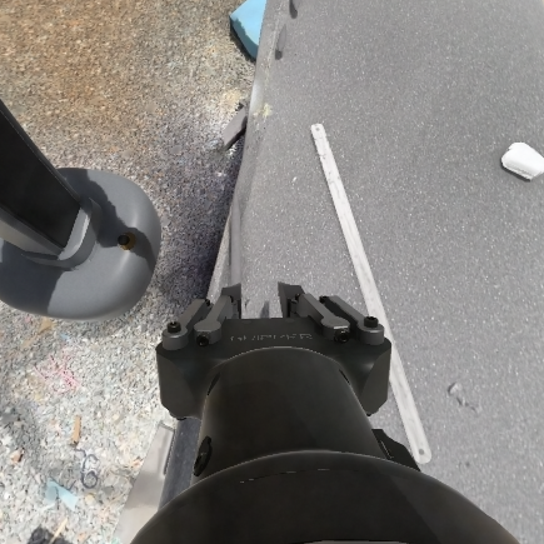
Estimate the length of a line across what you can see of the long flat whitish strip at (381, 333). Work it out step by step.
Actual size ~ 30.3 cm
Opposite edges: (313, 125), (424, 462)
Apparent size = sqrt((424 - 313)**2 + (462 - 125)**2) = 355 px
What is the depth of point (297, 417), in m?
0.063
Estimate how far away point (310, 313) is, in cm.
14.3
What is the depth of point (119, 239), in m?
1.007
